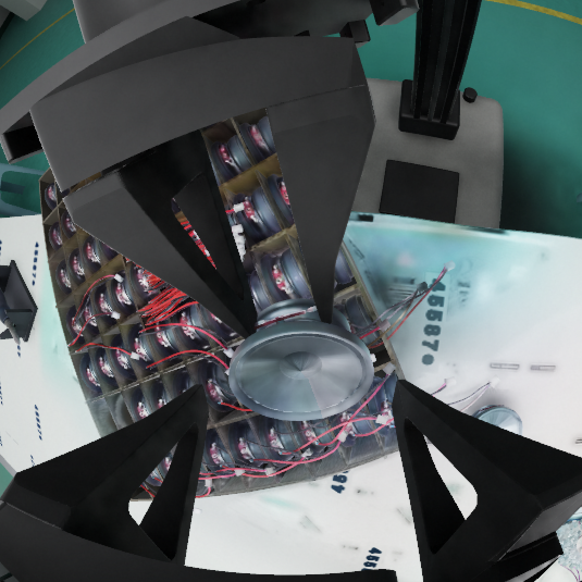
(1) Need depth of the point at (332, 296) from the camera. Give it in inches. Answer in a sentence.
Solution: Relative to the camera, the point at (332, 296) sits at a depth of 4in.
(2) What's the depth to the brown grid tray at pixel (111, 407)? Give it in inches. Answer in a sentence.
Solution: The distance from the camera to the brown grid tray at pixel (111, 407) is 11in.
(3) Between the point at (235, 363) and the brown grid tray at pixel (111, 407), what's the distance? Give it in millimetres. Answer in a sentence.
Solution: In the real scene, the point at (235, 363) and the brown grid tray at pixel (111, 407) are separated by 269mm, point to point.
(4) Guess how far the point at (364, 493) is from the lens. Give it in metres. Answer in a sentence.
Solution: Relative to the camera, the point at (364, 493) sits at a depth of 0.27m.
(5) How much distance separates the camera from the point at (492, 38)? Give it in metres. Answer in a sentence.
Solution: The estimated depth of the point at (492, 38) from the camera is 0.82m.
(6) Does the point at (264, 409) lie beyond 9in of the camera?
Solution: No.
